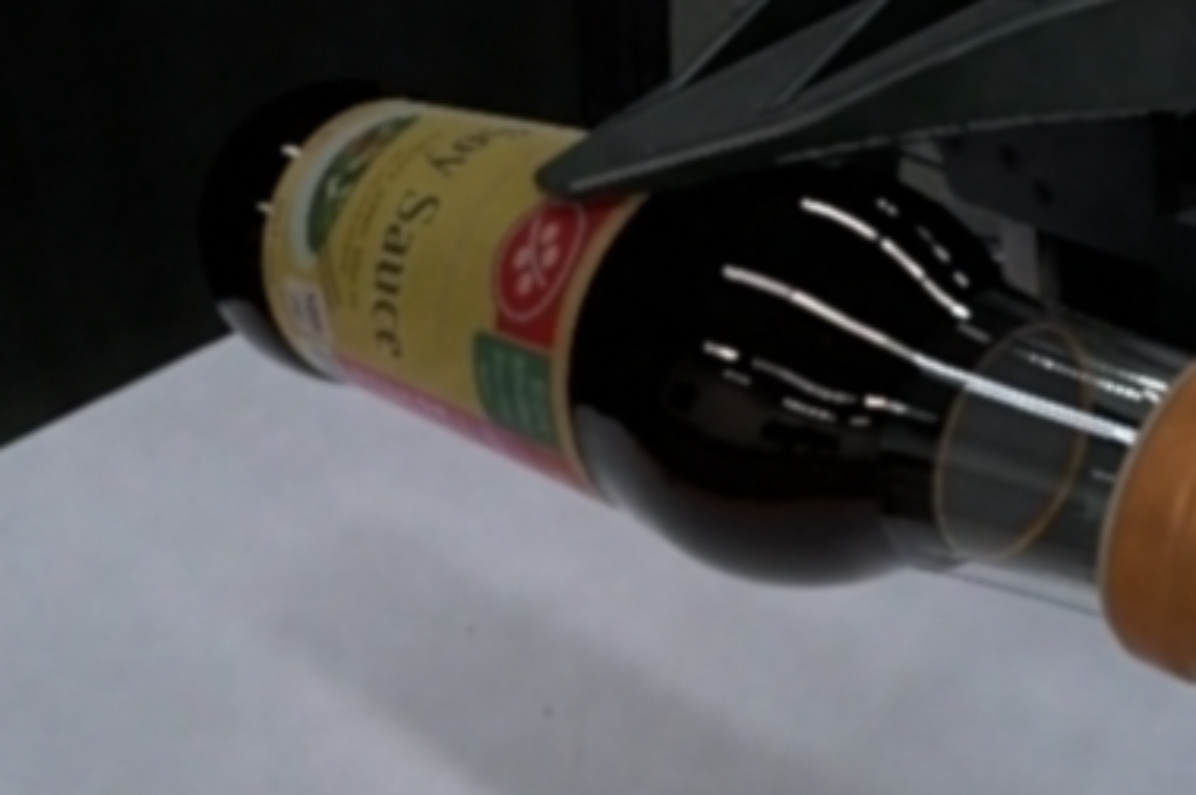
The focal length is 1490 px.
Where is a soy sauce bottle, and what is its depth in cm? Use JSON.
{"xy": [361, 241], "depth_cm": 27.3}
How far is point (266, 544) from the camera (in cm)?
55.9
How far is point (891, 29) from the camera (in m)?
0.229
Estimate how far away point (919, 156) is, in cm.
64.6
